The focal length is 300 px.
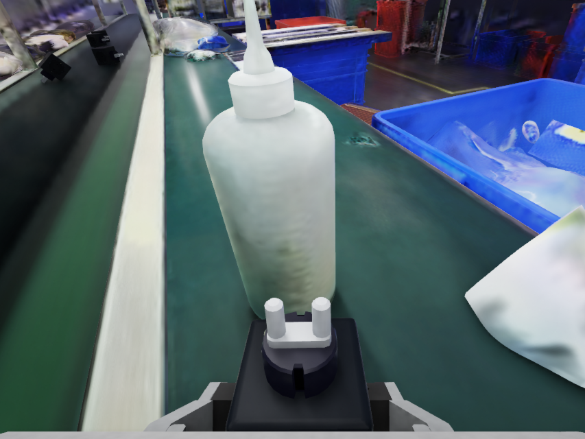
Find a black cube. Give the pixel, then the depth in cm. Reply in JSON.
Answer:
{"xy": [53, 63], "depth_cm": 100.6}

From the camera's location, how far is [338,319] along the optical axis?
155 mm

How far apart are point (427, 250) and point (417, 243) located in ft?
0.039

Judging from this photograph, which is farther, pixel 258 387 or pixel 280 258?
pixel 280 258

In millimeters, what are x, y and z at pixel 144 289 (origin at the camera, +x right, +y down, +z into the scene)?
(-129, 62, 271)

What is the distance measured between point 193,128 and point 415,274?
50.6 centimetres

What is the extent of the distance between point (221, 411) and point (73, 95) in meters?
1.022

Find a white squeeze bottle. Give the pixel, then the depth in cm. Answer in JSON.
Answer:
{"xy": [263, 224], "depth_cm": 16.5}

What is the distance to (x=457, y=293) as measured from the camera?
0.240 metres

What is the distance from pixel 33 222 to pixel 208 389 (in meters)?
0.375

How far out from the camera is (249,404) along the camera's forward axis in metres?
0.120

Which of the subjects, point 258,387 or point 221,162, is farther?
point 221,162

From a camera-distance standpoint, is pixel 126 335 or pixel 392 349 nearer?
pixel 392 349

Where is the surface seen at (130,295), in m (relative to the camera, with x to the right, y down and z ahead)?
(-0.139, 0.066, 0.267)

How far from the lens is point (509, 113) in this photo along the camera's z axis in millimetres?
821

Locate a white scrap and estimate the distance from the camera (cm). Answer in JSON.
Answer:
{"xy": [531, 313], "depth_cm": 18.2}

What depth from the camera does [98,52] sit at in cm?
118.4

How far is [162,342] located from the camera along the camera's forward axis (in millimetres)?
228

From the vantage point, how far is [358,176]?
40.1cm

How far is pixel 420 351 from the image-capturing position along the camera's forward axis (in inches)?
8.12
